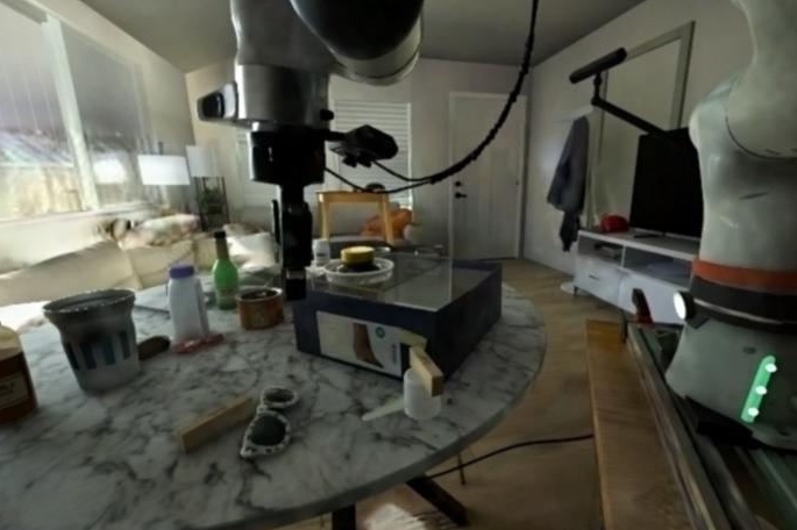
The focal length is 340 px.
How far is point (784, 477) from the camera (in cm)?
31.6
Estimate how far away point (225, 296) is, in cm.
75.9
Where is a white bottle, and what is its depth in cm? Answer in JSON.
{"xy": [182, 298], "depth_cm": 58.7}
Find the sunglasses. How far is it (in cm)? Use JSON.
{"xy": [269, 431], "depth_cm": 37.1}
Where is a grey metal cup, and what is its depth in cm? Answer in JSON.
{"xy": [108, 343], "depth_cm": 46.5}
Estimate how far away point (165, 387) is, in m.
0.479
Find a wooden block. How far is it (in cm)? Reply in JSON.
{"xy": [222, 419], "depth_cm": 38.7}
